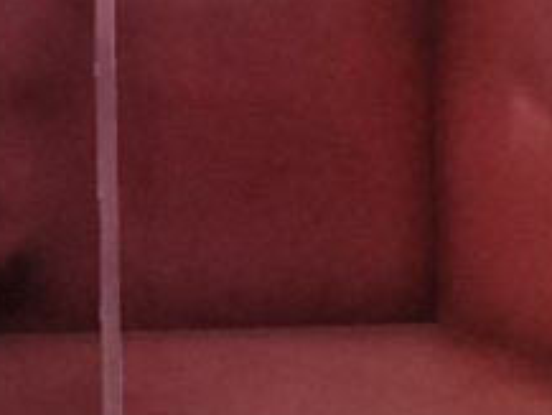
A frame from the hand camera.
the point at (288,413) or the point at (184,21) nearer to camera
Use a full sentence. Between the point at (288,413) and the point at (184,21), the one more in the foreground is the point at (288,413).
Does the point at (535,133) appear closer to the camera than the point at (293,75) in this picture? Yes
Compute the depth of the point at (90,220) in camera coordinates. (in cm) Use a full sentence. Seen from the camera, the point at (90,220) lies at a depth of 12.0 cm.
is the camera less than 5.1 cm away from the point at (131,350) No
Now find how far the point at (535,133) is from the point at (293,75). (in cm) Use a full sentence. The actual distance between the point at (293,75) and the point at (535,133) is close to 4.1 cm.
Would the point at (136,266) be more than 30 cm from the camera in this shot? No
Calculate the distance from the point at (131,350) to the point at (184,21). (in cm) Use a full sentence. The estimated distance from the point at (184,21) to the point at (131,350) is 5.7 cm.
